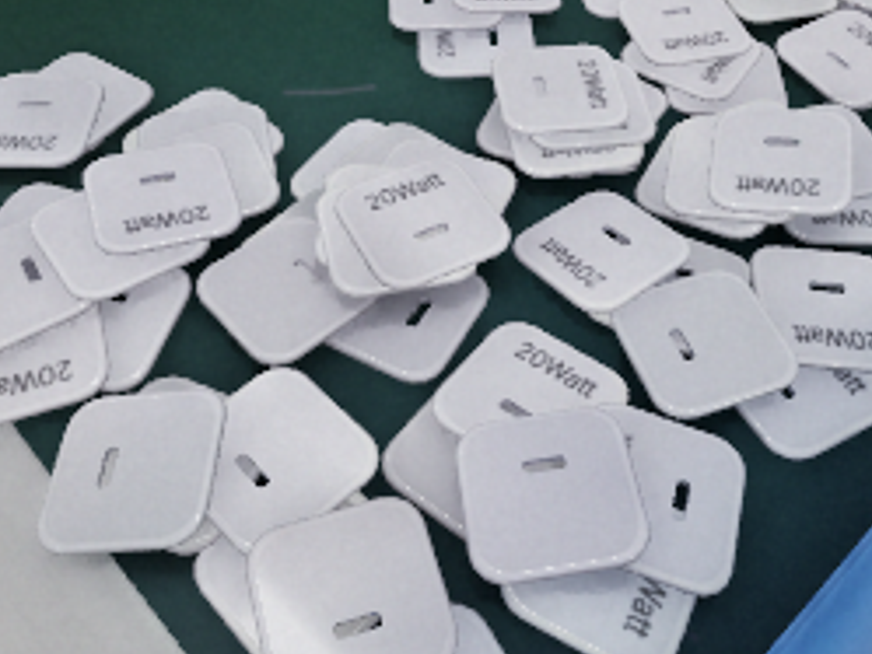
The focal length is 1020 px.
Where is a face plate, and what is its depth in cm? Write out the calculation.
Location: (173, 480)
Edges: (52, 477), (216, 467)
Size in pixels = √((216 - 52)² + (477 - 467)²) = 164 px
True size ≈ 3.1 cm
Distance = focal length × true size / size in pixels = 1020 × 3.1 / 164 = 19.3 cm
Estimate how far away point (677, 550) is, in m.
0.18
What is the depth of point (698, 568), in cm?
17.8
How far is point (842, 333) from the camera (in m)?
0.21
